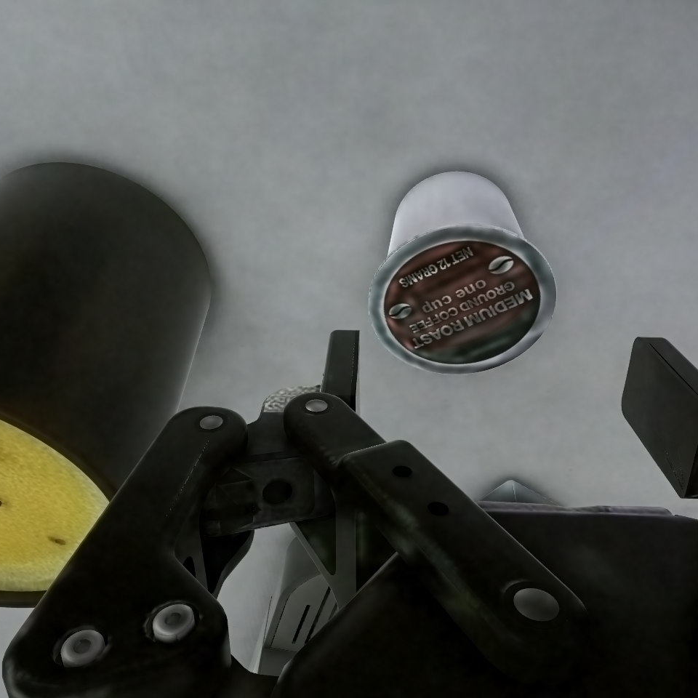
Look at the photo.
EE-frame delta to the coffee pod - left by 0.01 metres, up by 0.02 metres and forward by 0.01 metres
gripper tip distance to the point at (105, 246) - 0.11 metres
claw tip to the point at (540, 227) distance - 0.06 metres
